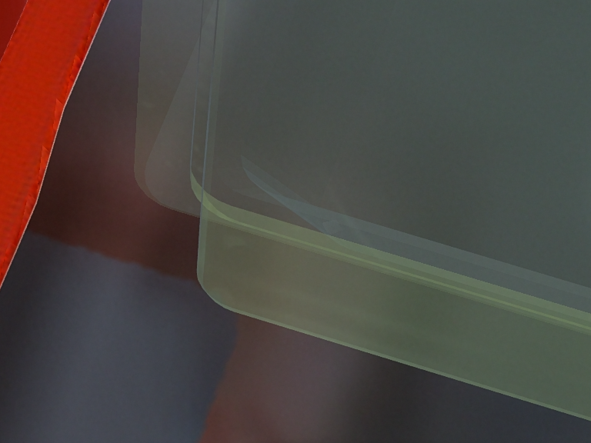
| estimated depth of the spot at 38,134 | 49.8 cm |
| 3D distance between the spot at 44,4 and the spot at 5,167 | 3.8 cm |
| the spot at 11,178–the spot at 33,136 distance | 1.0 cm |
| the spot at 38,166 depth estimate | 49.5 cm |
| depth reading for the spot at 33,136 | 49.8 cm |
